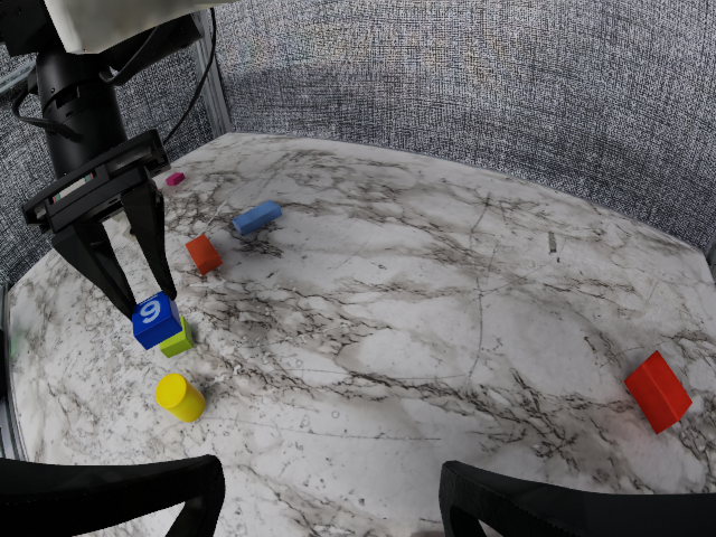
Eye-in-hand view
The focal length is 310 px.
Q1. Specify the displacement of the fingertips to the dark blue block seen at (152, 322), resolved along the gripper's left-right, up-down and forward-back axes.
A1. 116 mm left, 31 mm up and 83 mm forward, relative to the hand.

Q2. From the wrist camera view, how far is the yellow cylinder seen at (175, 399) from the fingertips?
A2. My estimate: 169 mm.

Q3. The distance from the gripper fingertips to the orange-red block seen at (203, 247) is what?
A3. Around 330 mm, I'd say.

Q4. Which horizontal and vertical shift centers the end effector on the light blue block seen at (262, 215)?
A4. 114 mm left and 141 mm up.

Q5. Where do I need to move, side to side and up and down, to be pointing at the point at (611, 336)?
A5. 242 mm right and 4 mm up in the gripper frame.

Q6. How big is the sideways gap from the hand to the red block seen at (647, 385), and which way?
A6. I'd say 233 mm right.

Q7. How far should the hand move laterally to line up with the point at (237, 363)?
A7. Roughly 94 mm left.

